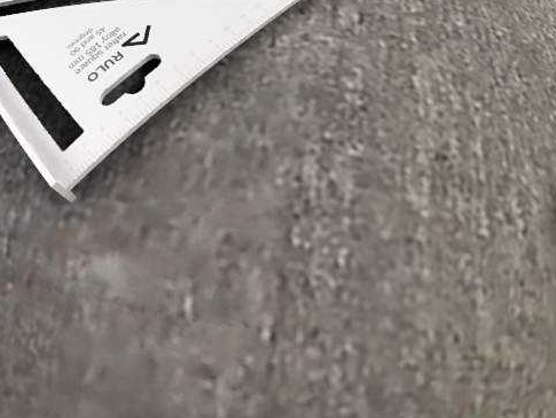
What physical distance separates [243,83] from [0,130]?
0.120 meters

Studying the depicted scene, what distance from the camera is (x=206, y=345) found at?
0.147m

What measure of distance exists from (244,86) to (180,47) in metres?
0.033

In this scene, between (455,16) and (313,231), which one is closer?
(313,231)

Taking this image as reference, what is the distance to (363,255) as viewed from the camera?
156 mm

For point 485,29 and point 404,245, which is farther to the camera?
point 485,29

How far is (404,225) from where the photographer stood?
6.26 inches

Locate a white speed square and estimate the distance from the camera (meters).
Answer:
(94, 64), 0.165 meters

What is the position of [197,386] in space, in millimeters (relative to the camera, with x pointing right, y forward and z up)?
(-29, 143, -65)

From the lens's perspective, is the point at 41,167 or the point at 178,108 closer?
the point at 41,167

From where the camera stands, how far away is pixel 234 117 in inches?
6.69

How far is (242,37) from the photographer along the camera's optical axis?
0.171 meters

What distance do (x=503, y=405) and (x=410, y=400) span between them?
0.042m

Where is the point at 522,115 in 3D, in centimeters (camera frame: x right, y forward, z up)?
(11.6, 17.3, 4.3)

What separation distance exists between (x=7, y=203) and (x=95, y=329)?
0.070m

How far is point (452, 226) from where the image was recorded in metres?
0.159

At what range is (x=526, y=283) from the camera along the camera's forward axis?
0.153 metres

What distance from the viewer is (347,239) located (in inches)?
6.20
